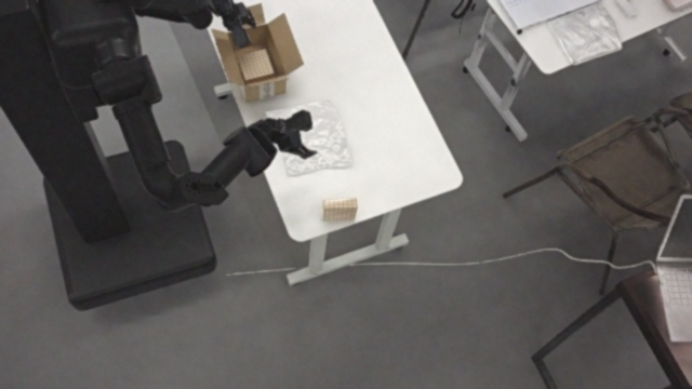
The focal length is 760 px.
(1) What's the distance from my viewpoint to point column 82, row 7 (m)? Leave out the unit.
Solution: 1.85
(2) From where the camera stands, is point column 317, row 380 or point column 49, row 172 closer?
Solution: point column 49, row 172
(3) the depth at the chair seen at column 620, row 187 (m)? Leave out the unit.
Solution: 2.97
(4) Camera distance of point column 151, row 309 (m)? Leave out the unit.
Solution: 3.03
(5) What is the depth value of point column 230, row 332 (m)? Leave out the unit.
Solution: 3.02
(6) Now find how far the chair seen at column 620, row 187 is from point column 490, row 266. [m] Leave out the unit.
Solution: 0.61
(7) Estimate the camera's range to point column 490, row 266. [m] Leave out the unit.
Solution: 3.21
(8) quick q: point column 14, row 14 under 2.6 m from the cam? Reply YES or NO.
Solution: YES.
